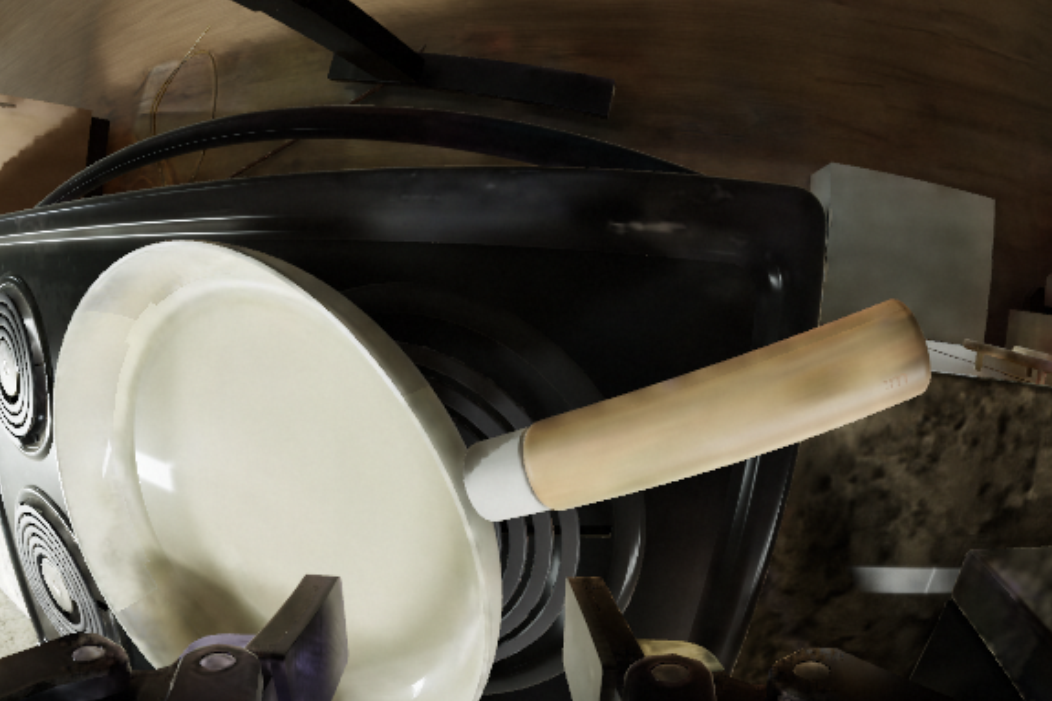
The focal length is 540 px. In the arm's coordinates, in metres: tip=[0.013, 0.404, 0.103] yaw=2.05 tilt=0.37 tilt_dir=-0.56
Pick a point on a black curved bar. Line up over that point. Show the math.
Black curved bar: pixel (194, 138)
Spot straight below the gripper: (524, 505)
Gap right in the picture ≈ -0.287 m
Gap up in the picture ≈ 0.180 m
Picture right, in the arm's axes = (cos(yaw), sin(yaw)) = (cos(2.05), sin(2.05)) = (-0.461, 0.887)
Picture up, in the arm's axes = (-sin(yaw), cos(yaw)) = (-0.887, -0.461)
Move = gap right × picture right + gap up × picture up = -0.287 × (-0.461, 0.887) + 0.180 × (-0.887, -0.461) = (-0.027, -0.338) m
Goal = tip + move = (0.013, 0.404) + (-0.027, -0.338) = (-0.014, 0.066) m
Distance to move = √((-0.027)² + (-0.338)²) = 0.339 m
Lined up before the move (within 0.02 m)? 0.339 ≥ 0.02, so no
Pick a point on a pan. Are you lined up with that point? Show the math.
Pan: pixel (236, 462)
Spot straight below the gripper: (524, 505)
Gap right in the picture ≈ -0.167 m
Gap up in the picture ≈ -0.027 m (as if seen from straight overhead; perspective puts the point's pixel above the landing spot)
Picture right, in the arm's axes = (cos(yaw), sin(yaw)) = (cos(2.05), sin(2.05)) = (-0.461, 0.887)
Picture up, in the arm's axes = (-sin(yaw), cos(yaw)) = (-0.887, -0.461)
Move = gap right × picture right + gap up × picture up = -0.167 × (-0.461, 0.887) + (-0.027) × (-0.887, -0.461) = (0.101, -0.136) m
Goal = tip + move = (0.013, 0.404) + (0.101, -0.136) = (0.114, 0.268) m
Distance to move = √(0.101² + (-0.136)²) = 0.169 m
Lined up (within 0.02 m)? 0.169 ≥ 0.02, so no
